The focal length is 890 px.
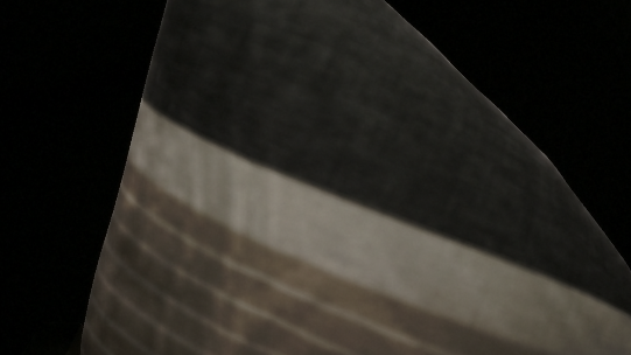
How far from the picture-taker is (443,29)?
1.776ft

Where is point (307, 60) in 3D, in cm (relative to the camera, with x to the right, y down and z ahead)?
(-0.1, -1.6, 12.0)

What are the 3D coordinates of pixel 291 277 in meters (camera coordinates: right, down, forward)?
(-0.003, 0.014, 0.127)

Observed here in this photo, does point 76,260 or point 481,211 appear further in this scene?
point 76,260

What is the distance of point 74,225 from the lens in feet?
1.444

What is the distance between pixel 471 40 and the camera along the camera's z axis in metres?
0.527

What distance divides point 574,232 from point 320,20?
52 mm

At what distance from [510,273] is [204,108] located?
0.165 ft

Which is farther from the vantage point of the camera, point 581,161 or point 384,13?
point 581,161

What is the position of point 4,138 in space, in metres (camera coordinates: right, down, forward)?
(-0.151, -0.019, 0.435)

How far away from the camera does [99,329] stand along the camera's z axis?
5.78 inches

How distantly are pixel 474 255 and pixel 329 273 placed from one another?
2.1 centimetres

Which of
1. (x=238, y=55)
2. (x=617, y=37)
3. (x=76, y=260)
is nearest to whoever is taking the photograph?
(x=238, y=55)

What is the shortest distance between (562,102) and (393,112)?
387 millimetres

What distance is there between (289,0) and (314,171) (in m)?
0.023

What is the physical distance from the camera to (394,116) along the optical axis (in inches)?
4.88

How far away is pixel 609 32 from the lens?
1.526 feet

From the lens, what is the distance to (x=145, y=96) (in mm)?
134

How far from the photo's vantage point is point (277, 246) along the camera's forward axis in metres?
0.126

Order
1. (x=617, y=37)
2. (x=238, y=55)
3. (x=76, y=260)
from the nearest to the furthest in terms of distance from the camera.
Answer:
(x=238, y=55) → (x=76, y=260) → (x=617, y=37)

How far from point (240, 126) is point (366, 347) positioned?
0.120 feet

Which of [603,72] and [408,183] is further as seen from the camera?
[603,72]

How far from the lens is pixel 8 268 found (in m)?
0.413
